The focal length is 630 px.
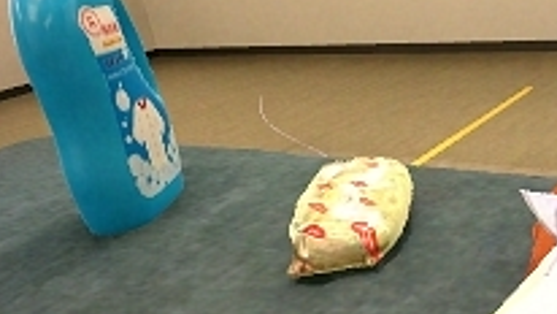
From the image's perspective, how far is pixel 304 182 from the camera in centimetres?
60.1

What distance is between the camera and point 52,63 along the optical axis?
0.527 metres

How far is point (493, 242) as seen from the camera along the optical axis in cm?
41.4

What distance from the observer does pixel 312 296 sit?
40.4cm

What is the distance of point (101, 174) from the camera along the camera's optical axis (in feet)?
1.811

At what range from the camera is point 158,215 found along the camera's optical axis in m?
0.594

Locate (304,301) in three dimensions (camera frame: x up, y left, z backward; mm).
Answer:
(-92, -17, -400)

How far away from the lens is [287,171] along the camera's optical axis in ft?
2.098

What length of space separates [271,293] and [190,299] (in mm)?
56

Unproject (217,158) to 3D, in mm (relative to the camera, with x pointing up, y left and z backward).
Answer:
(-4, 61, -728)

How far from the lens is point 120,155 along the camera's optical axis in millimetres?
559

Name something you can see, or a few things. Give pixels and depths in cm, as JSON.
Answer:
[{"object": "packet", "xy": [374, 209], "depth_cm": 43.2}, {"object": "blue pump bottle", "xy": [123, 115], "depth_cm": 56.3}]
